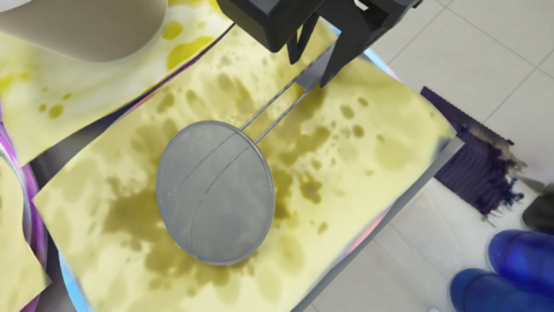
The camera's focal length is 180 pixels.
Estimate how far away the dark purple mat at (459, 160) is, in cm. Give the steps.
Actual size ≈ 40.1 cm
Edges: (442, 183), (486, 127)
Apparent size = sqrt((486 - 442)^2 + (183 - 127)^2) = 71 px
Distance = focal length * actual size / apparent size = 180 * 40.1 / 71 = 101.7 cm
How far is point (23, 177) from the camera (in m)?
0.262
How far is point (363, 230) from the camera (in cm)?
20.5
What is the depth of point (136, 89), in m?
0.258
